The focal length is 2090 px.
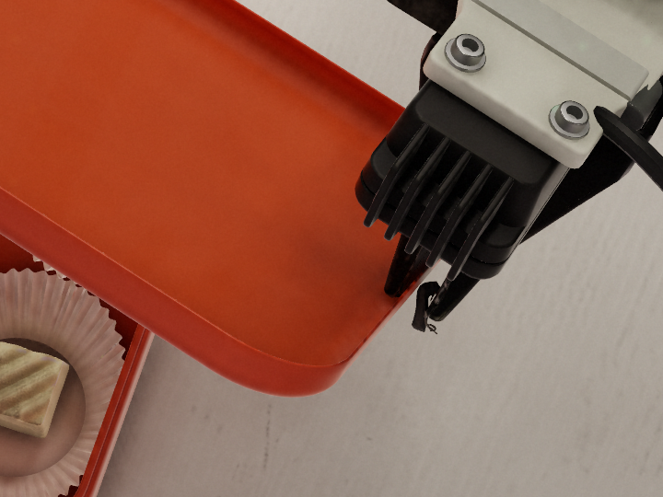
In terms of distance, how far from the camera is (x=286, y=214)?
21.78 inches

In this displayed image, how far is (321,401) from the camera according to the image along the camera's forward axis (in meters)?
0.71

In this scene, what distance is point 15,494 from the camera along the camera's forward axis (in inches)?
26.79

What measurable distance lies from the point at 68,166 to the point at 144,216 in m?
0.02

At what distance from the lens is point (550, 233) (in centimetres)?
73.7

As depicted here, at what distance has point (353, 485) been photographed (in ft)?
2.32

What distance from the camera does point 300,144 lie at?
1.958 ft

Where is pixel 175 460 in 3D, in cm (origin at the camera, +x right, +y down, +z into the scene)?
(-5.3, 7.2, 70.2)

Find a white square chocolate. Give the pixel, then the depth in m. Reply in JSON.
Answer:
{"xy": [18, 377], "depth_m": 0.684}

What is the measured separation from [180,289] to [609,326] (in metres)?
0.28

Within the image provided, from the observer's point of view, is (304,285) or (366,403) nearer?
(304,285)

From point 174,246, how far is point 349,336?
0.157 ft

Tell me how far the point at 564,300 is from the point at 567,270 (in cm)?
1.1

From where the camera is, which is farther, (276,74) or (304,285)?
(276,74)

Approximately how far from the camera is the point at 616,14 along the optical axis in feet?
1.46

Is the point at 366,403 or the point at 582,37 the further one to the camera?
the point at 366,403

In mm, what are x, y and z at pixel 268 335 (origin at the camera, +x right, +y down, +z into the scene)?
(-15, 21, 492)

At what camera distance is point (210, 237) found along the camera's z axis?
1.707 ft
